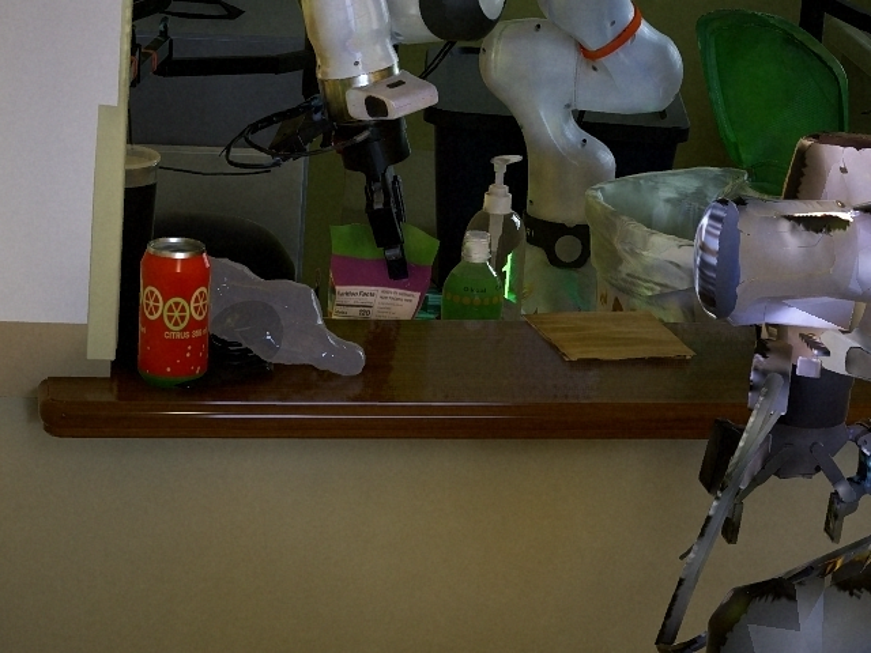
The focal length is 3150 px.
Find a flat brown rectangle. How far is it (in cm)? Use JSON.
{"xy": [641, 342], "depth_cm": 319.0}
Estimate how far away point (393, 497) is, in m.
3.079
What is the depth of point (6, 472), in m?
3.021
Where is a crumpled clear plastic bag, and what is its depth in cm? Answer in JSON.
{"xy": [300, 338], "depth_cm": 301.8}
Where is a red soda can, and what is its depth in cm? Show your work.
Location: (162, 282)
Edge pixels: (172, 387), (176, 236)
Apparent size = sqrt((176 - 172)^2 + (387 - 236)^2) = 151 px
True size ≈ 14.4 cm
Distance from the camera = focal length * true size / apparent size = 3150 * 14.4 / 151 = 300.4 cm
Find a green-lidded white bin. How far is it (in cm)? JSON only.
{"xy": [753, 68], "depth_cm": 358.9}
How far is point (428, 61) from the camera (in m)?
4.506
